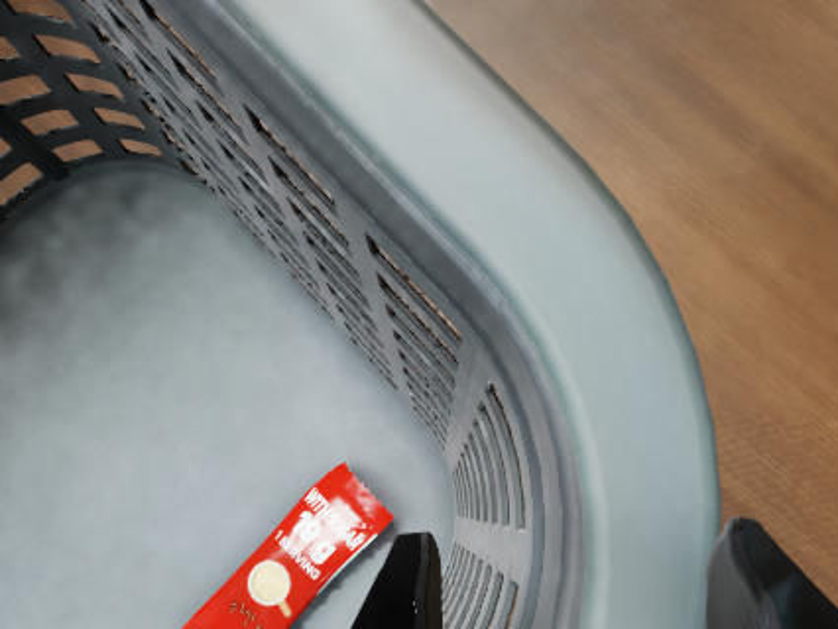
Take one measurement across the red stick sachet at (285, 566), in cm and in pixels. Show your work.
Actual size ≈ 2.9 cm
Edges: (261, 543), (316, 596)
Size in pixels = √((316 - 261)² + (596 - 543)²) = 76 px
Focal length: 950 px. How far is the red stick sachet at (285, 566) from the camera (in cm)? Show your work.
Distance from the camera = focal length · actual size / size in pixels = 950 · 2.9 / 76 = 36.2 cm
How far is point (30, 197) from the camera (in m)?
0.38
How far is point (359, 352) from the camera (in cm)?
37.3
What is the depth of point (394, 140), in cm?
13.3
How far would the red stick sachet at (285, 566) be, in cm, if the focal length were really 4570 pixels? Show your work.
Distance from the camera = focal length · actual size / size in pixels = 4570 · 2.9 / 76 = 174.4 cm
